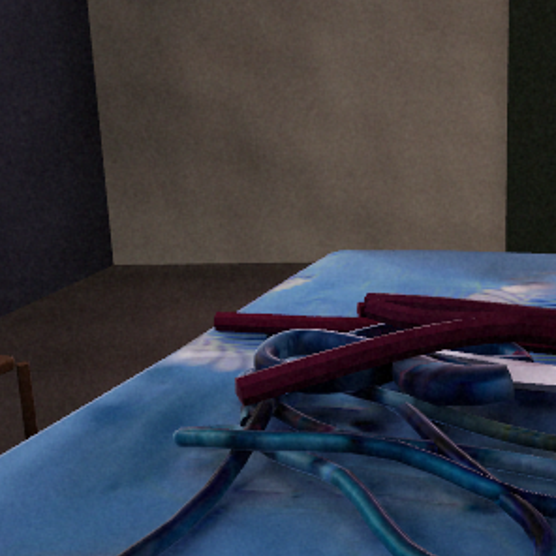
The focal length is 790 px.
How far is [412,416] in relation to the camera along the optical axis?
0.19m

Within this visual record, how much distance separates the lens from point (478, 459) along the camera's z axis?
0.559 feet

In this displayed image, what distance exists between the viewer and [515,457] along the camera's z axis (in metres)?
0.17

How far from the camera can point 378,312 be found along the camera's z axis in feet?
0.85

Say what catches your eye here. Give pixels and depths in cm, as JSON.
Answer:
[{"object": "dark red strands", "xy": [397, 346], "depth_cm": 19.8}]

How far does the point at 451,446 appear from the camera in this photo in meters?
0.17

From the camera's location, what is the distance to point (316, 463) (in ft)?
0.57

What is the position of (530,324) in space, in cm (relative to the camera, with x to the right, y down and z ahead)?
(6.7, 1.2, 20.3)

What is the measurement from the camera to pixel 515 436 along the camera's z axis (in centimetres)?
18.7

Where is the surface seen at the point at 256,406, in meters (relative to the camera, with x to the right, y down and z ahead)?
(-0.005, 0.033, 0.206)

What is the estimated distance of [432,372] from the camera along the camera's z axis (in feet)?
0.66
